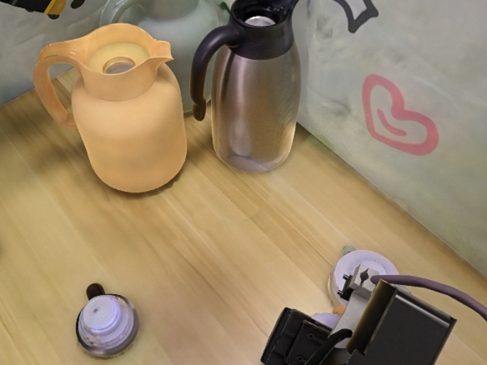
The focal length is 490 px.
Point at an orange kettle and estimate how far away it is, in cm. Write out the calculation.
Location: (145, 157)
Edge pixels: (91, 32), (145, 192)
Apparent size = √((145 − 91)² + (192 − 32)²) = 169 px
Physical size ≈ 24.4 cm
Depth = focal length × physical size / apparent size = 490 × 24.4 / 169 = 70.7 cm
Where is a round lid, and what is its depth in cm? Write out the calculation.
Location: (114, 333)
Edge pixels: (97, 355), (117, 295)
Apparent size = √((117 − 97)² + (355 − 295)²) = 63 px
Physical size ≈ 7.7 cm
Depth = focal length × physical size / apparent size = 490 × 7.7 / 63 = 59.9 cm
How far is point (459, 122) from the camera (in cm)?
53.6
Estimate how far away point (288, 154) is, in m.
0.805
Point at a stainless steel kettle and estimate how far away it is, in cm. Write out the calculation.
Location: (271, 99)
Edge pixels: (189, 81), (301, 82)
Apparent size = √((301 − 189)² + (82 − 81)²) = 112 px
Physical size ≈ 15.4 cm
Depth = focal length × physical size / apparent size = 490 × 15.4 / 112 = 67.4 cm
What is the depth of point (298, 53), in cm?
65.6
